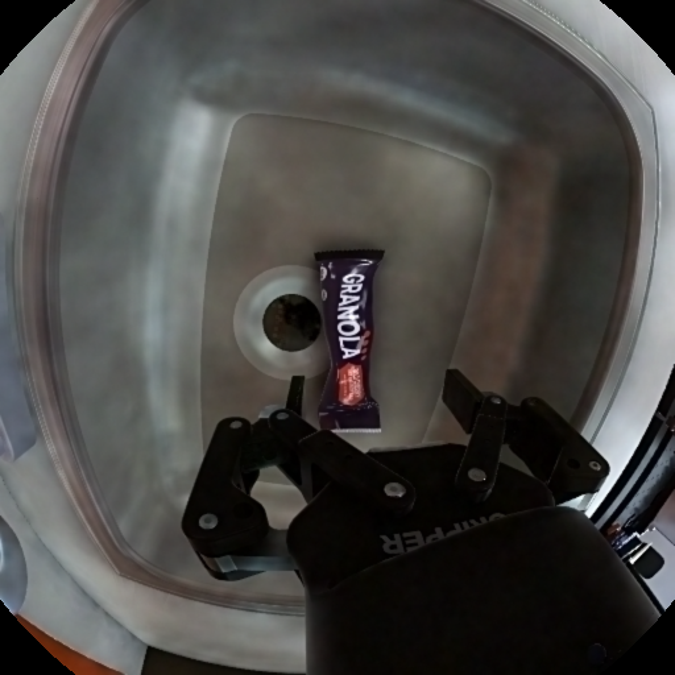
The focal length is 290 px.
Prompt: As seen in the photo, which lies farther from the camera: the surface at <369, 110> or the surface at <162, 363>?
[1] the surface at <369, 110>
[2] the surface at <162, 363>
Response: 2

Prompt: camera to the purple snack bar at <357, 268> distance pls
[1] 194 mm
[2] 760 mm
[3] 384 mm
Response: 1

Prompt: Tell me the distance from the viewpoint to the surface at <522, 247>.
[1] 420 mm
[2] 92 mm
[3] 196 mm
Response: 3

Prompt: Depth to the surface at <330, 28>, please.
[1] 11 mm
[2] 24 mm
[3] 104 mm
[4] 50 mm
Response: 3

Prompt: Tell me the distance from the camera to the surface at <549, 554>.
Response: 28 mm

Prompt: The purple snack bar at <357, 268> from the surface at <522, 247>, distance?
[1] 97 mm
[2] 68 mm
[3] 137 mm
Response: 3

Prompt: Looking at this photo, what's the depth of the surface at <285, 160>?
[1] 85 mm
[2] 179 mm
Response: 2

